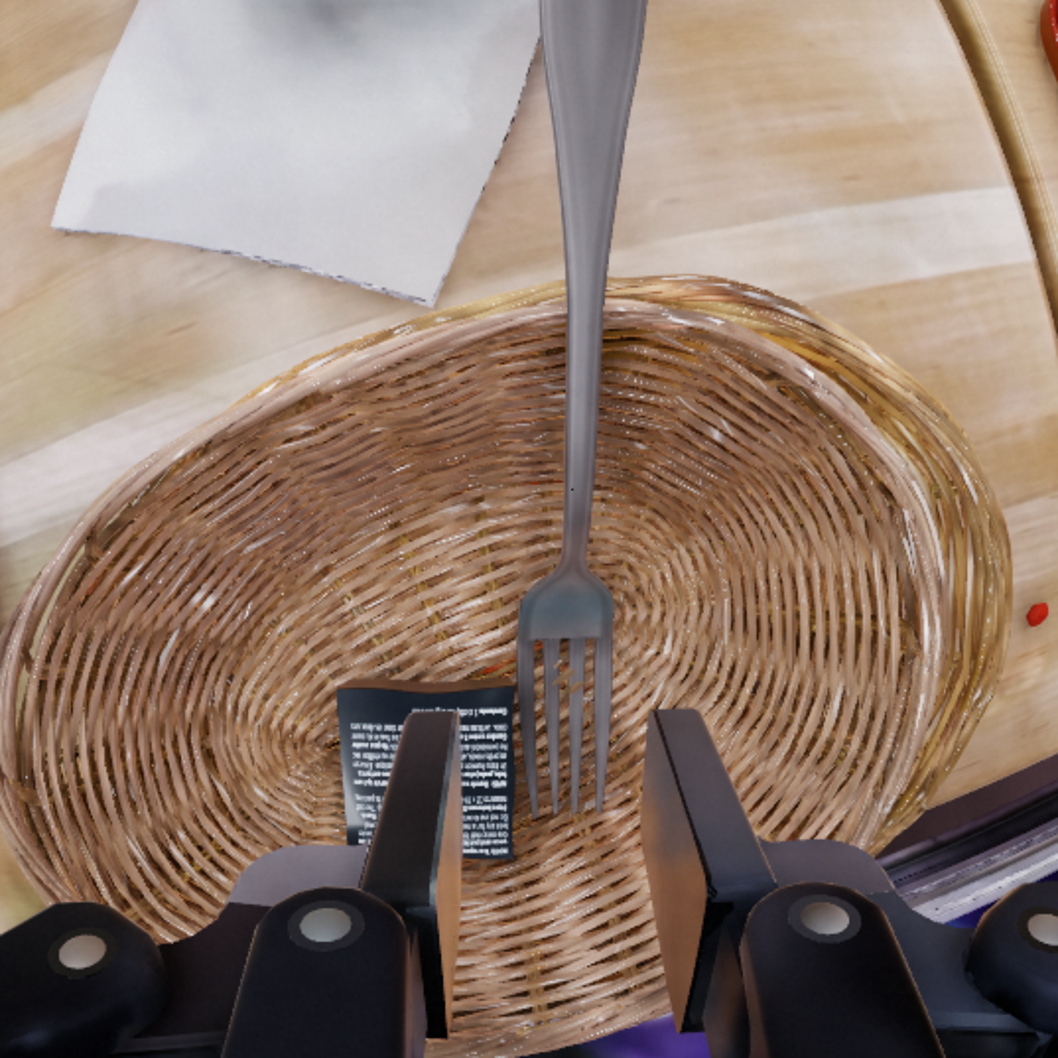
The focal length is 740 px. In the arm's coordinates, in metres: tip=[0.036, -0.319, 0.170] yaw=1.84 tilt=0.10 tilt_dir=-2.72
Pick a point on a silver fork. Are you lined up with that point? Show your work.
Silver fork: pixel (578, 44)
Spot straight below the gripper: (547, 617)
Offset right in the image ≈ 0.005 m
Offset up in the image ≈ 0.121 m
Image right, in the arm's axes = (cos(yaw), sin(yaw)) = (cos(1.84), sin(1.84)) = (-0.266, 0.964)
Image up, in the arm's axes = (-sin(yaw), cos(yaw)) = (-0.964, -0.266)
Move = offset right × image right + offset up × image up = 0.005 × (-0.266, 0.964) + 0.121 × (-0.964, -0.266) = (-0.118, -0.027) m
Goal = tip + move = (0.036, -0.319) + (-0.118, -0.027) = (-0.082, -0.346) m
Length of the move = √((-0.118)² + (-0.027)²) = 0.121 m
Lined up (within 0.02 m)? 0.121 ≥ 0.02, so no
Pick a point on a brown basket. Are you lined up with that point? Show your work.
Brown basket: pixel (284, 727)
Spot straight below the gripper: (547, 617)
Offset right in the image ≈ -0.071 m
Offset up in the image ≈ -0.032 m
Image right, in the arm's axes = (cos(yaw), sin(yaw)) = (cos(1.84), sin(1.84)) = (-0.266, 0.964)
Image up, in the arm's axes = (-sin(yaw), cos(yaw)) = (-0.964, -0.266)
Move = offset right × image right + offset up × image up = -0.071 × (-0.266, 0.964) + (-0.032) × (-0.964, -0.266) = (0.050, -0.060) m
Goal = tip + move = (0.036, -0.319) + (0.050, -0.060) = (0.086, -0.379) m
Length of the move = √(0.050² + (-0.060)²) = 0.078 m
Lined up (within 0.02 m)? 0.078 ≥ 0.02, so no
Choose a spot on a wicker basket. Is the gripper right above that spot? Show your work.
Wicker basket: pixel (988, 643)
Spot straight below the gripper: (547, 617)
Offset right in the image ≈ 0.099 m
Offset up in the image ≈ 0.003 m
Image right, in the arm's axes = (cos(yaw), sin(yaw)) = (cos(1.84), sin(1.84)) = (-0.266, 0.964)
Image up, in the arm's axes = (-sin(yaw), cos(yaw)) = (-0.964, -0.266)
Move = offset right × image right + offset up × image up = 0.099 × (-0.266, 0.964) + 0.003 × (-0.964, -0.266) = (-0.029, 0.095) m
Goal = tip + move = (0.036, -0.319) + (-0.029, 0.095) = (0.007, -0.224) m
Length of the move = √((-0.029)² + 0.095²) = 0.099 m
Lined up (within 0.02 m)? 0.099 ≥ 0.02, so no
